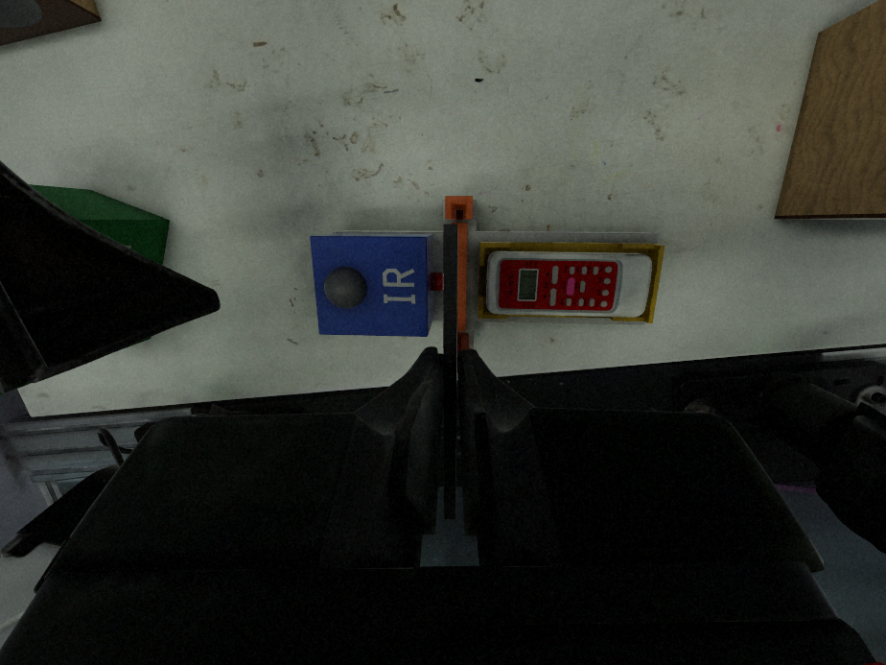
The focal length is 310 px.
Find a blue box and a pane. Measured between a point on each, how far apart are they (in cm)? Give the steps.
Blue box: at (394, 267), depth ≈ 23.7 cm
Pane: at (451, 289), depth ≈ 11.3 cm
Difference across the image ≈ 4.6 cm
Depth difference = 23.7 - 11.3 = 12.4 cm
Distance = √(difference across the image² + depth difference²) = √(4.6² + 12.4²) = 13.2 cm
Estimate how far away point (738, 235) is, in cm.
29.4
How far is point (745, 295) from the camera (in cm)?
30.6
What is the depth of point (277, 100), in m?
0.287
